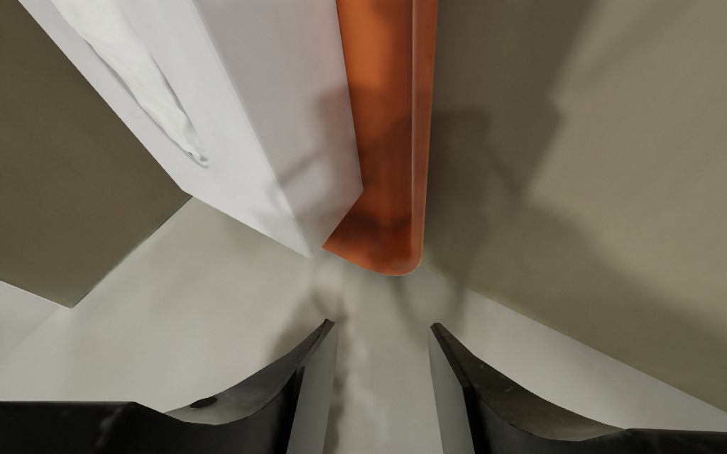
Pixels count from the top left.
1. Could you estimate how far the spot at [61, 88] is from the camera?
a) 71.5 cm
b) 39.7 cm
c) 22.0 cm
c)
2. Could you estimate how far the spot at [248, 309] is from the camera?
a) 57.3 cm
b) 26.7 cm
b)
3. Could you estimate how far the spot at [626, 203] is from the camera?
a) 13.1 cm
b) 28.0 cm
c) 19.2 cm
a)
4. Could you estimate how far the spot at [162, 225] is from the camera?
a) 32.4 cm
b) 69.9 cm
a)
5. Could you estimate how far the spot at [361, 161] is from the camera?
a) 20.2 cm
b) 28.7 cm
a)
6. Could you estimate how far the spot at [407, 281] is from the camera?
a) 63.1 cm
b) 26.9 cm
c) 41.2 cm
b)
